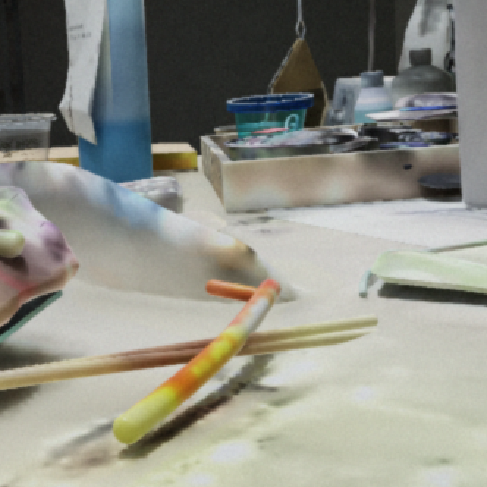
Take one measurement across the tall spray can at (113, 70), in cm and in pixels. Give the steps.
Real span ≈ 6.7 cm
Edge pixels: (68, 73), (146, 69)
Span in pixels = sqrt((146 - 68)^2 + (73 - 69)^2) = 78 px
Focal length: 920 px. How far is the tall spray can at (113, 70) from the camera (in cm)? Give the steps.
Distance = focal length * real span / span in pixels = 920 * 6.7 / 78 = 79.0 cm
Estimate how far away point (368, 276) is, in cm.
40.5
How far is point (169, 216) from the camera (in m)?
0.371
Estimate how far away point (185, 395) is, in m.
0.258
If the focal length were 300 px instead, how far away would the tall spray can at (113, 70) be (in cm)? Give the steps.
Distance = focal length * real span / span in pixels = 300 * 6.7 / 78 = 25.8 cm
